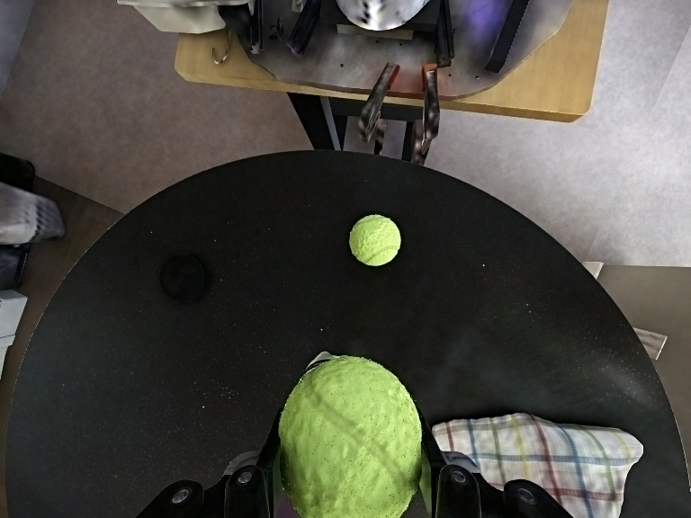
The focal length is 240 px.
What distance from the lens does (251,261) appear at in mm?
378

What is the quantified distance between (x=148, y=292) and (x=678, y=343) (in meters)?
1.26

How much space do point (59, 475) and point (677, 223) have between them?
79.28 inches

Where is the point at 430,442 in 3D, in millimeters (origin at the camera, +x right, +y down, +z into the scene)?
(36, 77, 101)

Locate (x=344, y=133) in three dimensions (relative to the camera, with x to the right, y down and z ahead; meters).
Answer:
(-0.006, -0.527, 1.015)

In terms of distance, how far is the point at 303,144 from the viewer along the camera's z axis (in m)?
1.14

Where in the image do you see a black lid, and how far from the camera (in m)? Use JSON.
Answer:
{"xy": [177, 277], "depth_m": 0.380}

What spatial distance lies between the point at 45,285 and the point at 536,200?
2.45m

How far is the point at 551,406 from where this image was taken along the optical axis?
13.32 inches

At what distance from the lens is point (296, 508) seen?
9.4 centimetres

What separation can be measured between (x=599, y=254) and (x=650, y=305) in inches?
13.92

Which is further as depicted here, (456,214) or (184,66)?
(184,66)

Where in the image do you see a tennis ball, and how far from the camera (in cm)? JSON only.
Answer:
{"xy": [331, 427], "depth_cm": 9.2}

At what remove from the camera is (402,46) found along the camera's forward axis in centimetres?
37.4

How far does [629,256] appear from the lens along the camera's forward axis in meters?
1.02

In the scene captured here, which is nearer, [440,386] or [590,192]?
[440,386]

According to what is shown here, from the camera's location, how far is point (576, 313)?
0.34 m

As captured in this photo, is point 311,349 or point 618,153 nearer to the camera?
point 311,349

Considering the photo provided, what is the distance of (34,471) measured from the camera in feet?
1.35
